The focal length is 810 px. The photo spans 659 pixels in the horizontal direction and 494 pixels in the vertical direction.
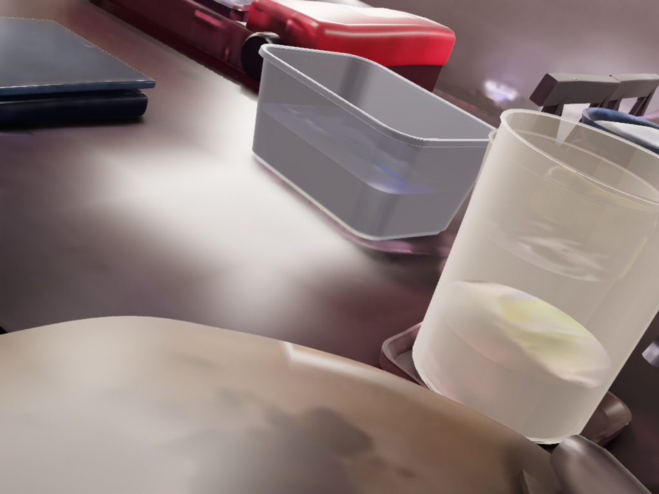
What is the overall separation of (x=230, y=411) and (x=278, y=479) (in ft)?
0.100

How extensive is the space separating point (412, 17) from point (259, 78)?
22.4 cm

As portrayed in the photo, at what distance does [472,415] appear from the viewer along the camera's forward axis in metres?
0.297

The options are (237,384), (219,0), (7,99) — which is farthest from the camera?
(219,0)

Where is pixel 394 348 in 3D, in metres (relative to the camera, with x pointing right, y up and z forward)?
(0.031, -0.048, 0.383)

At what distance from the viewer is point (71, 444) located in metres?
0.221

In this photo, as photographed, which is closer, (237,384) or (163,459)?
(163,459)

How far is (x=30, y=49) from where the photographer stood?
53.3 centimetres

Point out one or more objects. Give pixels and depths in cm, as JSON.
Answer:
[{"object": "dark blue rectangular slab", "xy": [78, 68], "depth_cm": 52.6}, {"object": "grey plastic tub", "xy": [374, 129], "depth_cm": 46.6}]

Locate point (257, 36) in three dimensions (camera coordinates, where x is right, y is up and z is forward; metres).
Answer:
(-0.059, 0.173, 0.666)

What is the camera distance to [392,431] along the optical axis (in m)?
0.273

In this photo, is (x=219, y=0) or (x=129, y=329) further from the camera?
(x=219, y=0)

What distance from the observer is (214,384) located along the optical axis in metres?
0.264

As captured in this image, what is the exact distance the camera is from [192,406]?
251 mm

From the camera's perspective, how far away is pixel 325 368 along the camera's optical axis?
29.3 cm

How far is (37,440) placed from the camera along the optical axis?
8.60 inches

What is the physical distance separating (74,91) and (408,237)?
0.764 feet

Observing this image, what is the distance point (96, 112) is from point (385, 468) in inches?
14.01
